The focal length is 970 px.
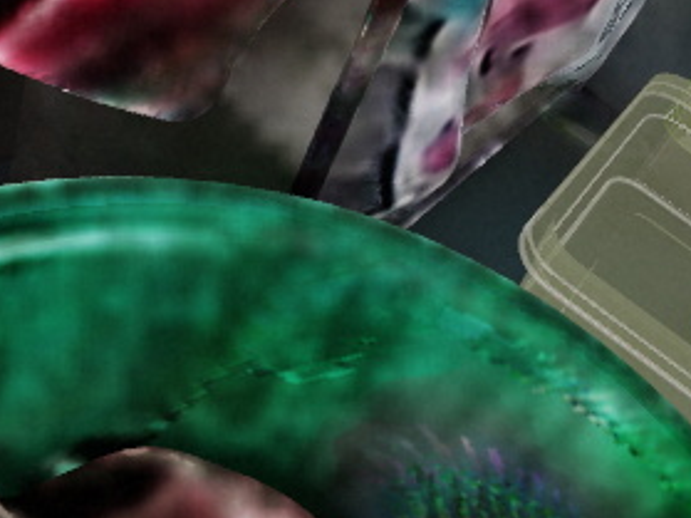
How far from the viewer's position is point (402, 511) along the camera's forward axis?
245 mm

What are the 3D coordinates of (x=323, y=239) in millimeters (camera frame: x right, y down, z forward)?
(-5, -4, 210)

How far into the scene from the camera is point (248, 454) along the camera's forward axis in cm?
24.8

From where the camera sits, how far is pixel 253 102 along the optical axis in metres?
0.23

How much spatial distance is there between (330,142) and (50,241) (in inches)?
2.55

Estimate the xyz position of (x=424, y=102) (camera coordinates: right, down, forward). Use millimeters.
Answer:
(27, -53, 328)

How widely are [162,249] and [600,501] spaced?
0.358 ft

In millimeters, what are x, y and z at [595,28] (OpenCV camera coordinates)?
(102, -94, 385)

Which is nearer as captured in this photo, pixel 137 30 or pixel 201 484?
pixel 137 30

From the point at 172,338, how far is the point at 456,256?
66 millimetres

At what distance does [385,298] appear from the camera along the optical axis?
21.6 centimetres

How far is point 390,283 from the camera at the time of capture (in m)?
0.21

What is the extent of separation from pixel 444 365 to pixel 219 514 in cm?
6.2

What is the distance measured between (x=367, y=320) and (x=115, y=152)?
0.09 meters

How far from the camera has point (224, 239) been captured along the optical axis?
8.06 inches

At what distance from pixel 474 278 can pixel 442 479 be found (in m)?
0.05

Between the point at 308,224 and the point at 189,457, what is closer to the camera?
the point at 308,224

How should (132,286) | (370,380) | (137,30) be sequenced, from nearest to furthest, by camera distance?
(137,30) < (132,286) < (370,380)

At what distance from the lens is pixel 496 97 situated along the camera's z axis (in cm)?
38.7

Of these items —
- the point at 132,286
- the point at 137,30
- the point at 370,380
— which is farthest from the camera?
the point at 370,380

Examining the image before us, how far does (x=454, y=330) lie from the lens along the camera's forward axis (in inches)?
8.53

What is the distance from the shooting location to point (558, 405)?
214 millimetres
